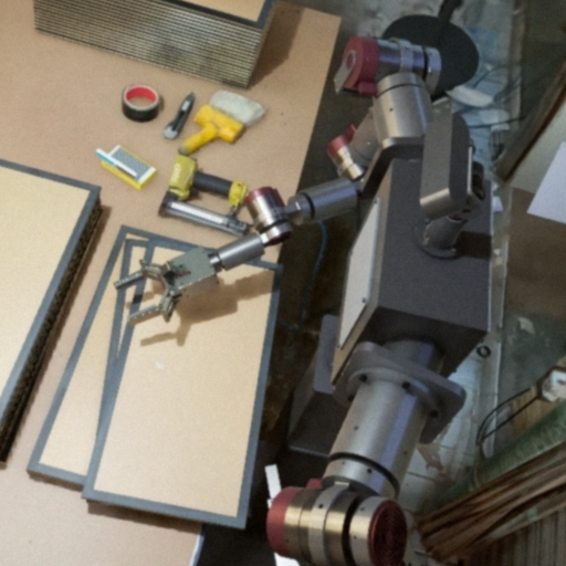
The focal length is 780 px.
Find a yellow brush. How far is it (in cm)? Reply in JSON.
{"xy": [219, 115], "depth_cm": 199.2}
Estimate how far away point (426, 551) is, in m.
2.45
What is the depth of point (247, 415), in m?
1.56
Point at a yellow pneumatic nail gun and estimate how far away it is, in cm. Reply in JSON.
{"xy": [177, 191], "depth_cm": 183.5}
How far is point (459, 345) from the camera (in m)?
1.12
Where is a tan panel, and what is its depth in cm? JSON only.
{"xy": [66, 463], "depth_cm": 148.6}
